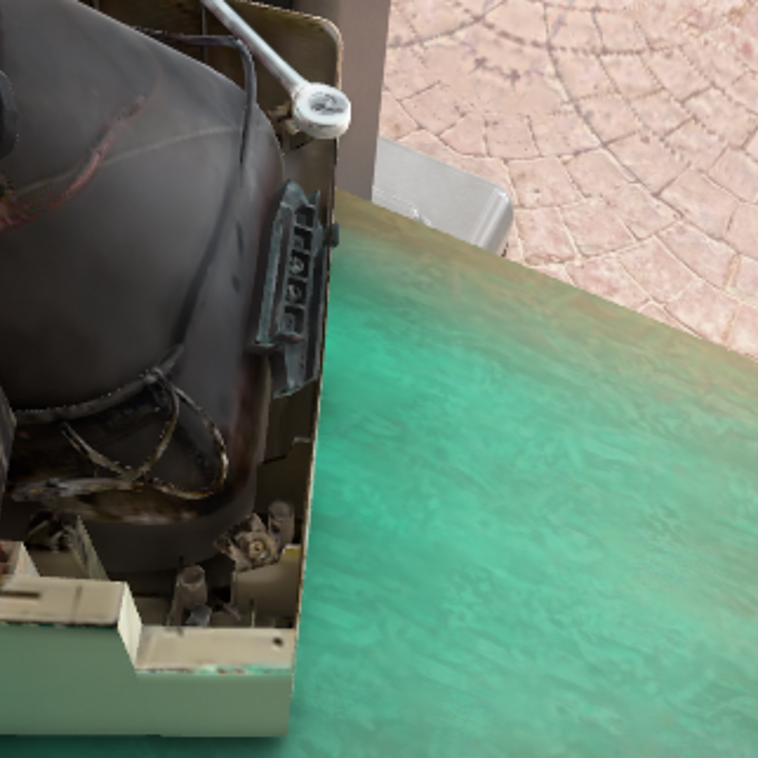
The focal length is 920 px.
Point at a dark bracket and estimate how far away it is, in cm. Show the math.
Pixel: (288, 328)
Edges: (254, 287), (324, 293)
Apparent span = √((324 − 254)² + (293 − 287)²) = 70 px
Actual span ≈ 3.8 cm
Depth = focal length × actual span / apparent span = 920 × 3.8 / 70 = 49.9 cm
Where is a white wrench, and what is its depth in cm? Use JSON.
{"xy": [314, 102], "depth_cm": 56.3}
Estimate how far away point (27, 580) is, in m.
0.341
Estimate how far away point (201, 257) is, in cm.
45.4
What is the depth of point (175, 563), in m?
0.495
